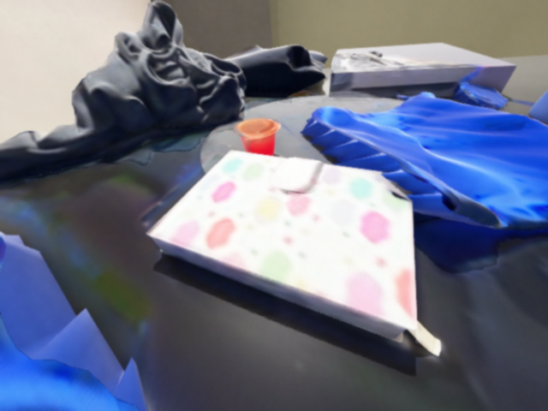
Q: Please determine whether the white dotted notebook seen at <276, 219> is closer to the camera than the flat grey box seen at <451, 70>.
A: Yep.
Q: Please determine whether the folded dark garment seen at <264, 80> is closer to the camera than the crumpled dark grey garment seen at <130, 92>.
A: Nope.
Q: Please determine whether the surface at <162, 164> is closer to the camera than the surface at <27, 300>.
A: Nope.
